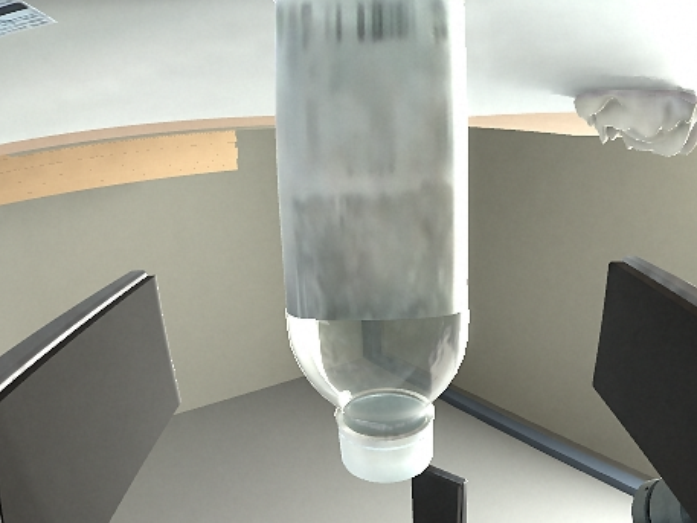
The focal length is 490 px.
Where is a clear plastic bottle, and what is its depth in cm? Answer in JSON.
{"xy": [366, 12], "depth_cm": 12.1}
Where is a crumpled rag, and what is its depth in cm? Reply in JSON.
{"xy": [636, 121], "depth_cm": 39.5}
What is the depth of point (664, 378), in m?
0.072
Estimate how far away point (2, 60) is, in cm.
15.3
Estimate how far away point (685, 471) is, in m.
0.064
